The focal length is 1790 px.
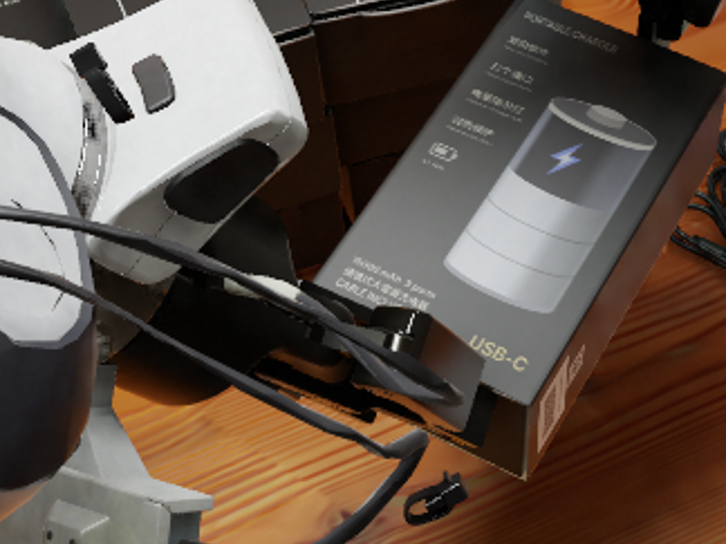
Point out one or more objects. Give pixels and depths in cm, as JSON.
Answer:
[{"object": "black power bank box", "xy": [561, 236], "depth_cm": 69.9}]

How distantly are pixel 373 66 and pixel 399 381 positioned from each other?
0.39 m

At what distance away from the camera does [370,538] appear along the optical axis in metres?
0.85

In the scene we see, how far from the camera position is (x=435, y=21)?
824 millimetres

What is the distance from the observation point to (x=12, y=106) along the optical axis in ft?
1.59

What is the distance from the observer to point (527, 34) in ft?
2.49

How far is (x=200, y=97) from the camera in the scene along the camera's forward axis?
0.51m

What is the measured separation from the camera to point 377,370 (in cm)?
47.6

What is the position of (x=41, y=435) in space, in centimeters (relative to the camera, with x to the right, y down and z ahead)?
(-7.2, 3.6, 41.0)

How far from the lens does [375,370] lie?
0.48 meters

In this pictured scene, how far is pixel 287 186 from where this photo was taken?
888mm

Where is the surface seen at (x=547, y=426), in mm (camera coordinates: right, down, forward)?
(72, 60, 700)
